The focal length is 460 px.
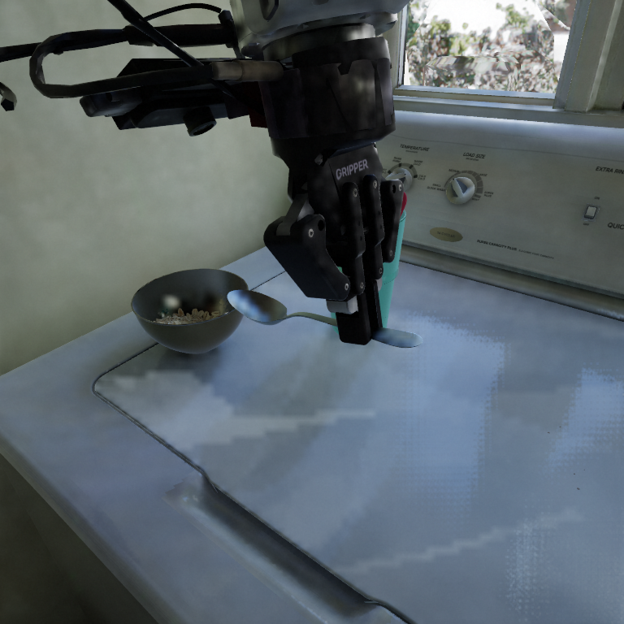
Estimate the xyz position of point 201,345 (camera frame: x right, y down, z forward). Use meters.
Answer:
(-0.111, 0.034, 0.461)

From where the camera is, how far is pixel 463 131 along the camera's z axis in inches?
26.13

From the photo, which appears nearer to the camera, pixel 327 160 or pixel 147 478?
pixel 327 160

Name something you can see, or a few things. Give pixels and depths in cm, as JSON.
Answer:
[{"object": "dark grey bowl", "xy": [177, 294], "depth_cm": 53.6}, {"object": "small washer knob", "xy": [461, 188], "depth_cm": 63.1}, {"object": "silver spoon", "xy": [266, 311], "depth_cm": 37.7}]

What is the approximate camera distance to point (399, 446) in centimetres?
38.4

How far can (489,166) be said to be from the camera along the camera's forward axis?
0.632m

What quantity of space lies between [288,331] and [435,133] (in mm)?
391

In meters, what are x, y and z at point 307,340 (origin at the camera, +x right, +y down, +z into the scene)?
(-0.005, 0.033, 0.518)

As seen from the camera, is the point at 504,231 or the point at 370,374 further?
the point at 504,231

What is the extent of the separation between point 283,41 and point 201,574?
318 mm

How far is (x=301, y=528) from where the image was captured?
1.049 feet

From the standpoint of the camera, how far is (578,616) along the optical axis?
0.269m

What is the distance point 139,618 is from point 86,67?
1.801 ft

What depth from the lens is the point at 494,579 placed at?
0.288 m

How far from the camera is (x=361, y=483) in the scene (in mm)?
353

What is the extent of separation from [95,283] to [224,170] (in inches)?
10.21

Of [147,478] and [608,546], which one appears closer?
[608,546]

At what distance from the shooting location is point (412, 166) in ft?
2.265
